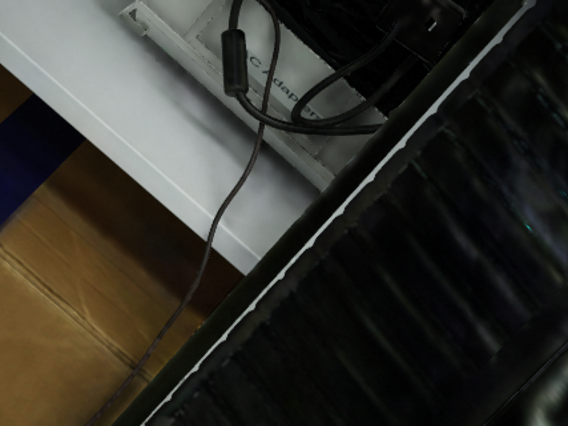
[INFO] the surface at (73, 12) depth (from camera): 1.55 meters
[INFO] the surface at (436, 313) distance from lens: 1.39 meters
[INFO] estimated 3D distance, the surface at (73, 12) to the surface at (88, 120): 0.10 meters
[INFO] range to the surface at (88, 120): 1.48 meters
